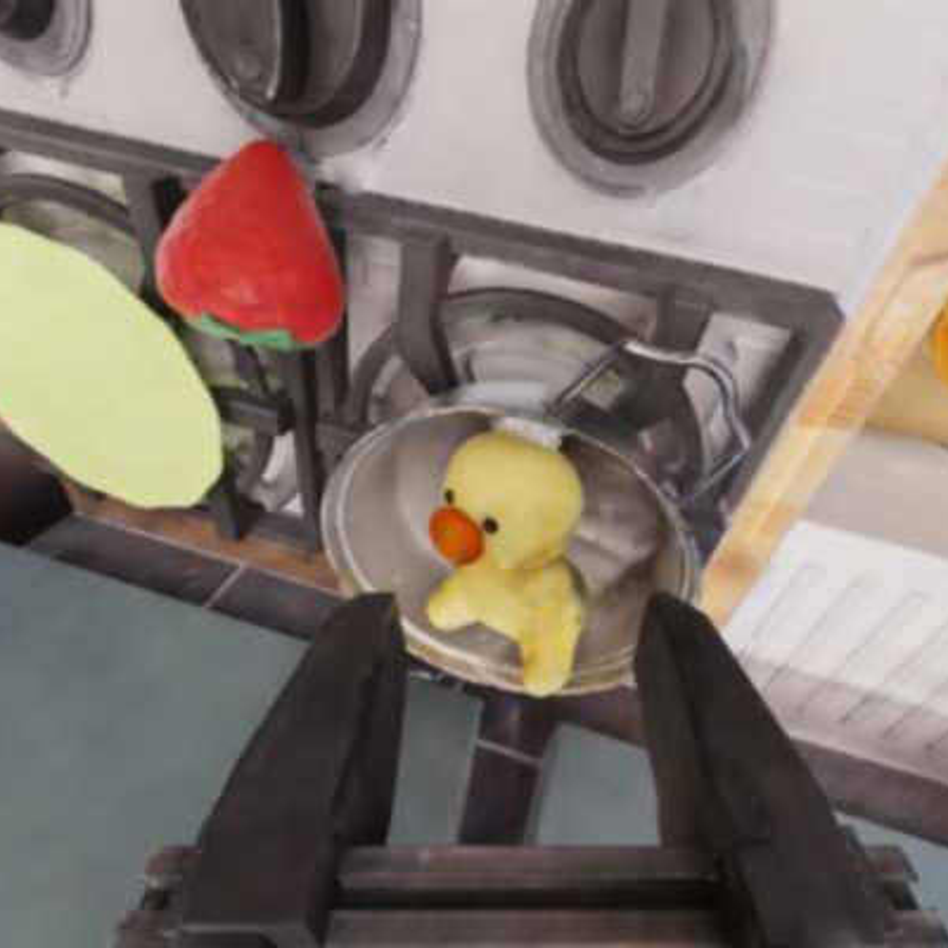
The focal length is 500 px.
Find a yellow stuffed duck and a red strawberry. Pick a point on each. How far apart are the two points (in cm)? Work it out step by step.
Yellow stuffed duck: pixel (532, 487), depth ~ 11.3 cm
Red strawberry: pixel (235, 221), depth ~ 10.3 cm
Offset in the image plane ~ 8.3 cm
Depth offset = 11.3 - 10.3 = 1.0 cm
Total distance = sqrt(offset in the image plane**2 + depth offset**2) = sqrt(8.3**2 + 1.0**2) = 8.4 cm
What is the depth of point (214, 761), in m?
0.156
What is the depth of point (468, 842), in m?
0.180
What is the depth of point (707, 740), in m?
0.068
